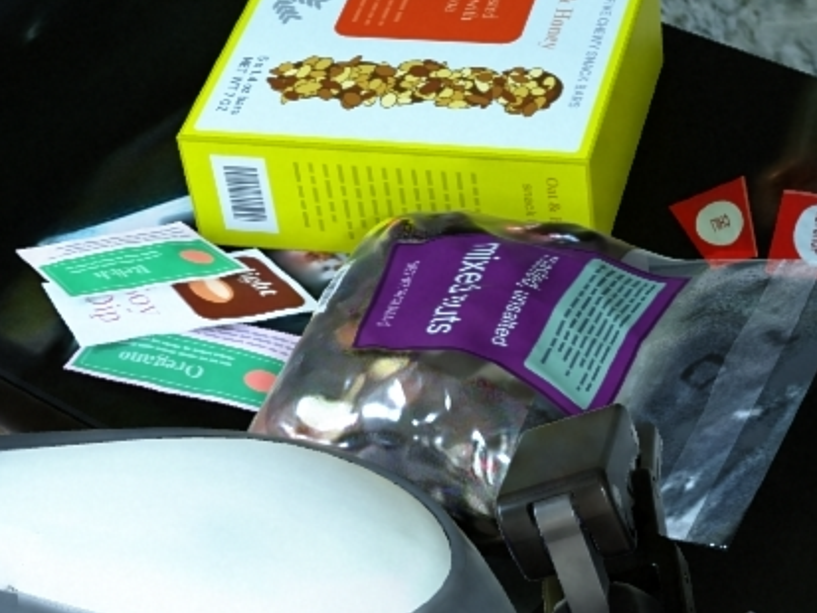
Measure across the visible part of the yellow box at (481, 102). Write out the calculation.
True size ≈ 17.0 cm
Edges: (200, 92), (648, 109)
Size in pixels = √((648 - 200)² + (109 - 92)²) = 448 px
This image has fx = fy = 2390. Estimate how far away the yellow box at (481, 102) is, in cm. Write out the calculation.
Distance = focal length × true size / size in pixels = 2390 × 17.0 / 448 = 90.7 cm
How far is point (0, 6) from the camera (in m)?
1.046
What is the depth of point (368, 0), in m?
0.924
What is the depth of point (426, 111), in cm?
86.7
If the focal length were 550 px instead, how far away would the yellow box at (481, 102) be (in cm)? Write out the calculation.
Distance = focal length × true size / size in pixels = 550 × 17.0 / 448 = 20.9 cm
